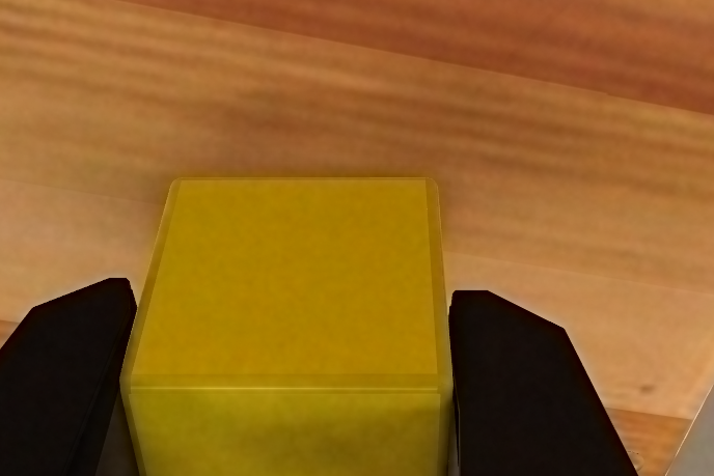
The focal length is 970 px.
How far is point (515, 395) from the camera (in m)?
0.086
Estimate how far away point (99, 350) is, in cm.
8.7
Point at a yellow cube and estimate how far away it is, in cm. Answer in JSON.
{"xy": [258, 364], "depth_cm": 8.6}
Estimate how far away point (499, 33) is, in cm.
12.1
